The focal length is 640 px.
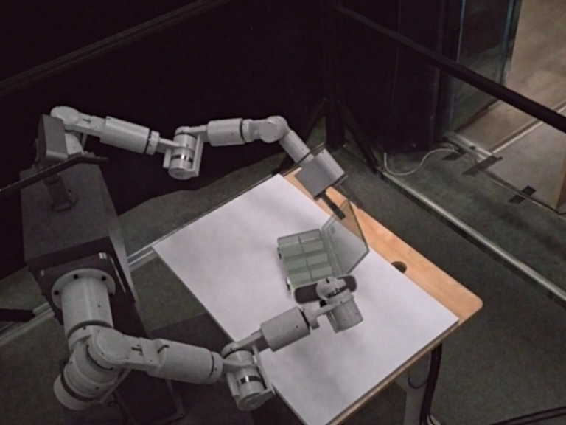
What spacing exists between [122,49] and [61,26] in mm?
261

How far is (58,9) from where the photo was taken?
227.4 centimetres

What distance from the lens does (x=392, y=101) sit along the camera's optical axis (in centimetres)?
296.5

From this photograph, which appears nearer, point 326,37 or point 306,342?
point 306,342

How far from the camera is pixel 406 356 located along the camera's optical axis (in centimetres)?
164.8

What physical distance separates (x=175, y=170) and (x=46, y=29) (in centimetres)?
92.5

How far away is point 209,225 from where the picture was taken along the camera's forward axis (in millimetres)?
2044

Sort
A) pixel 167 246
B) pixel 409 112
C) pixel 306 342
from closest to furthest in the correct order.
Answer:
1. pixel 306 342
2. pixel 167 246
3. pixel 409 112

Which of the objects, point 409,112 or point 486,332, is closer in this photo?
point 486,332

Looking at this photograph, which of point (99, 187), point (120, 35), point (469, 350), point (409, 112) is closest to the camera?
point (99, 187)

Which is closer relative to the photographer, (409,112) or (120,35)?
(120,35)

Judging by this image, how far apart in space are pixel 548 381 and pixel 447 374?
13.88 inches

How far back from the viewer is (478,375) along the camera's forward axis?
234.8 cm

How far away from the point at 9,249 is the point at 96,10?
111.8cm

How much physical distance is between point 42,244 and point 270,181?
95.4cm

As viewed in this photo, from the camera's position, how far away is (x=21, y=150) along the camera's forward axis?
248.7cm

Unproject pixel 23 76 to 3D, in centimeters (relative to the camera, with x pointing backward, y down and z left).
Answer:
(-209.5, -44.3, 84.6)

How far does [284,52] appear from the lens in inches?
120.31

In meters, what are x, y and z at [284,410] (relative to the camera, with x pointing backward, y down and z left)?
(-2.323, 0.715, -0.004)

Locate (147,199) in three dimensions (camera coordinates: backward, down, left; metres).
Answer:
(-3.179, -0.064, 0.669)

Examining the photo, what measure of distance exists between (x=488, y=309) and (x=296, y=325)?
137.2 cm

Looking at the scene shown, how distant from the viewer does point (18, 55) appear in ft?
7.493

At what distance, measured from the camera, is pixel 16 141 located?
2454 millimetres
